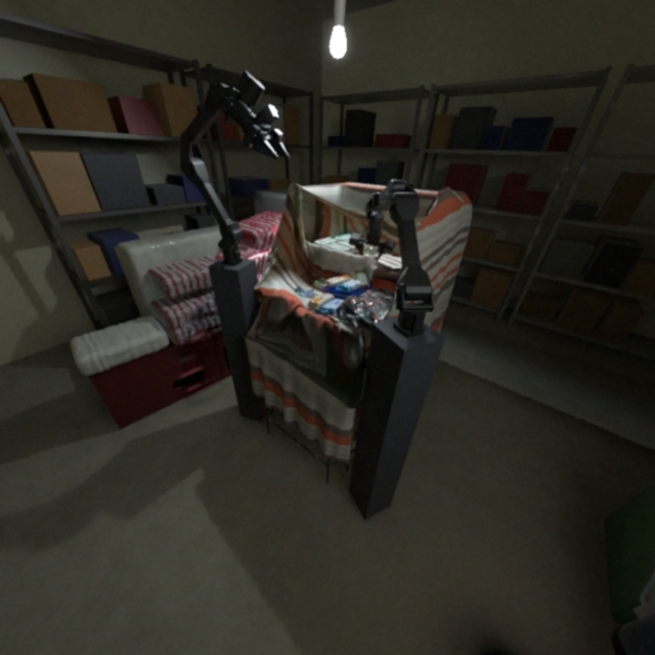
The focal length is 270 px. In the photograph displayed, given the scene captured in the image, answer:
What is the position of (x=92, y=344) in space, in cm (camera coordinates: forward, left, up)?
(134.0, 116.4, -8.4)

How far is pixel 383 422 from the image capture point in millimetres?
851

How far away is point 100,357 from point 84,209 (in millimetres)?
1088

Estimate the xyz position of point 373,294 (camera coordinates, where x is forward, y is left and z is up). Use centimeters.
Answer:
(103.9, -17.5, 12.8)

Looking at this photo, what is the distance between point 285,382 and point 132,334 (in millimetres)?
942

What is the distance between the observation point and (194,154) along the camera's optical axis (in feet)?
3.253

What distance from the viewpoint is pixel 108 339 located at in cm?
138.1

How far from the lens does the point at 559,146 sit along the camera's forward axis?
1.979 meters

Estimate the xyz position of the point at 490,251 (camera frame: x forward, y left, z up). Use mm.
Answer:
(2547, -1538, 718)

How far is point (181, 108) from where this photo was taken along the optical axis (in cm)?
191.8

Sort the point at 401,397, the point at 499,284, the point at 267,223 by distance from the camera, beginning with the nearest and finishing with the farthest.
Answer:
the point at 401,397, the point at 267,223, the point at 499,284

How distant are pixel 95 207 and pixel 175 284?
928mm

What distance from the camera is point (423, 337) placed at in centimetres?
73.0

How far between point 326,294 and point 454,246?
1.871 ft

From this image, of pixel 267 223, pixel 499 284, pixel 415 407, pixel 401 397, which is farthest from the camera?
pixel 499 284

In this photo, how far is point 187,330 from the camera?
1525mm

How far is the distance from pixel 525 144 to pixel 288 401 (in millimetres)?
2577

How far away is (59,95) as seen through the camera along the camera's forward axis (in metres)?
1.503

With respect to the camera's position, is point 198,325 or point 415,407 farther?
point 198,325

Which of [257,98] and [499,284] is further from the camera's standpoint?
[499,284]

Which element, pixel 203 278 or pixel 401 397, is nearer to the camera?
pixel 401 397

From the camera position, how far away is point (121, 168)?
181.1 cm

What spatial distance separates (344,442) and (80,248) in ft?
6.934
